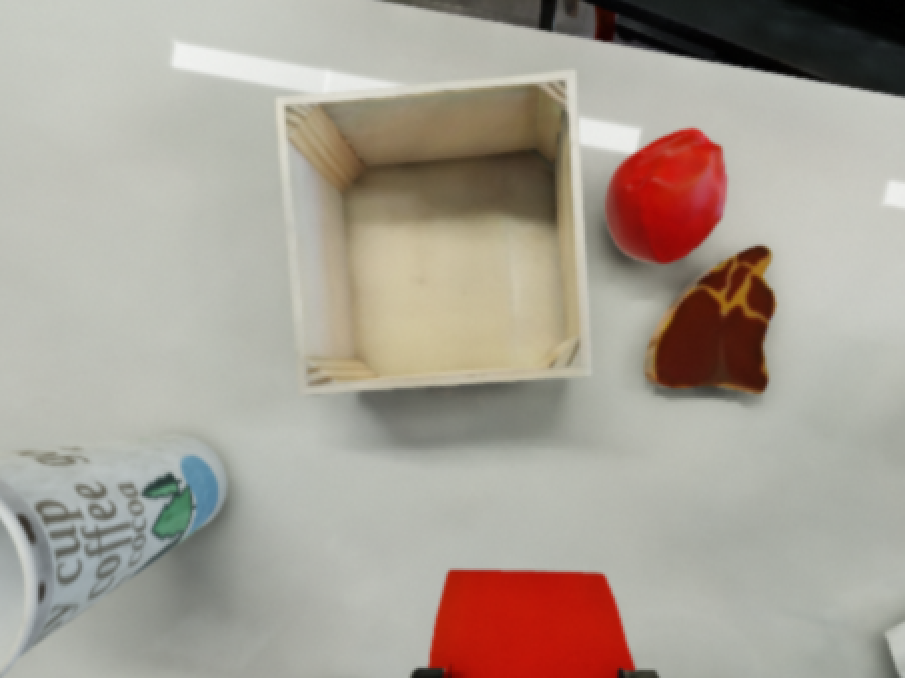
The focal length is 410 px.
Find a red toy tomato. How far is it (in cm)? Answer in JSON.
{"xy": [663, 181], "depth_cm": 18.8}
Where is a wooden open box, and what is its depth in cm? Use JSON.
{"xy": [497, 287], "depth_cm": 23.9}
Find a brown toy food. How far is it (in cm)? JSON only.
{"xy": [701, 331], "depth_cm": 22.8}
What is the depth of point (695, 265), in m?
0.240
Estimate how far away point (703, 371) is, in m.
0.229
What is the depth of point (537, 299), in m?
0.239
